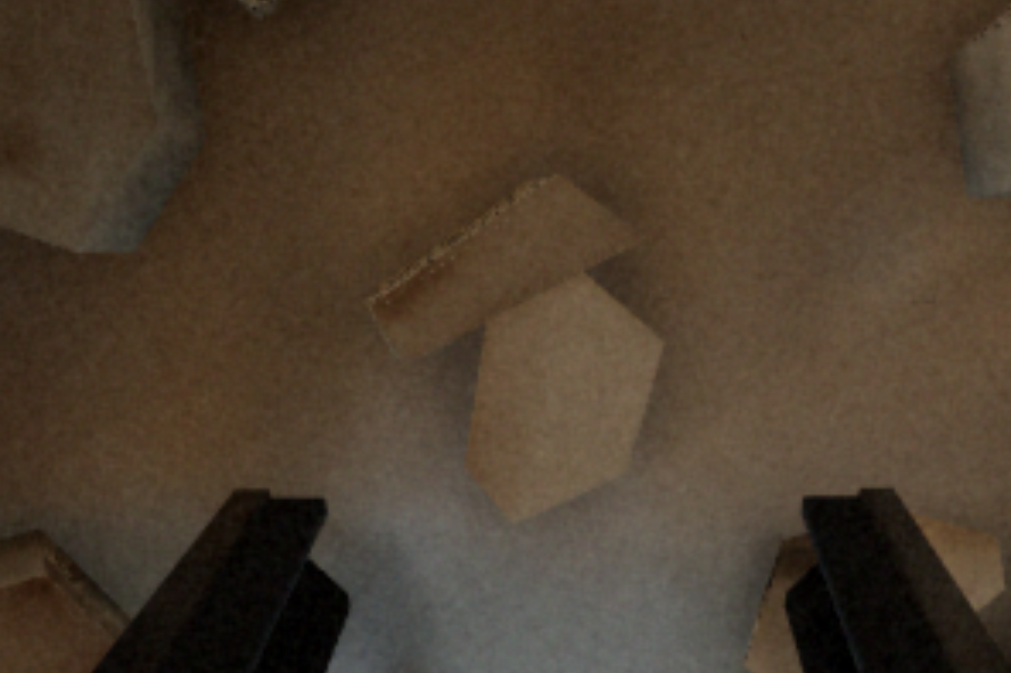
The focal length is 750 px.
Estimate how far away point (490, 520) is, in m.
0.132
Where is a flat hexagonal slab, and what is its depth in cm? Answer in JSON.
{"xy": [531, 380], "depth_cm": 10.1}
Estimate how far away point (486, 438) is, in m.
0.105
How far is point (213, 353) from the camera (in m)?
0.108
